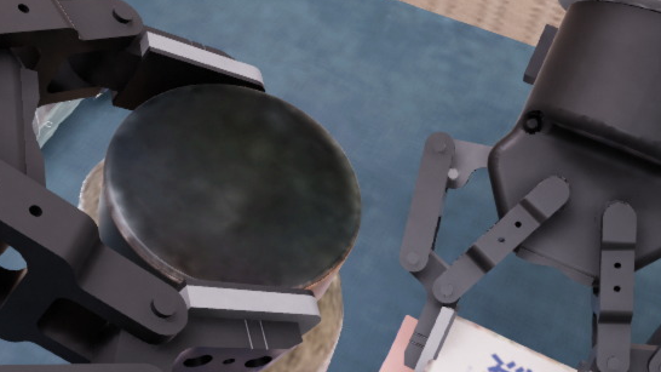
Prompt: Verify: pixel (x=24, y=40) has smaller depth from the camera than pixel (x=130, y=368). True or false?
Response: False.

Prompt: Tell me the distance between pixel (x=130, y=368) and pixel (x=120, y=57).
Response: The Euclidean distance from pixel (x=130, y=368) to pixel (x=120, y=57) measures 0.089 m.

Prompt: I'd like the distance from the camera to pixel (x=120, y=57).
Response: The scene depth at pixel (x=120, y=57) is 0.200 m.

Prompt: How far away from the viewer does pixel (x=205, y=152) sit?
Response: Along the camera's viewing axis, pixel (x=205, y=152) is 0.199 m out.

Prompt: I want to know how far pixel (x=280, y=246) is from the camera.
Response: Pixel (x=280, y=246) appears at a camera distance of 0.189 m.

